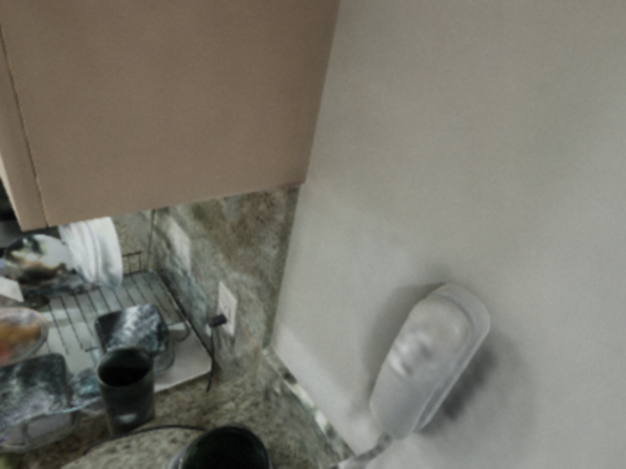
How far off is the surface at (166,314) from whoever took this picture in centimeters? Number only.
104.8
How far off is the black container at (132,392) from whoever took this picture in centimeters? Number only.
66.1
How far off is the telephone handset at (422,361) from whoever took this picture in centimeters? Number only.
37.5
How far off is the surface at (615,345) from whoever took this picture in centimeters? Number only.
29.7
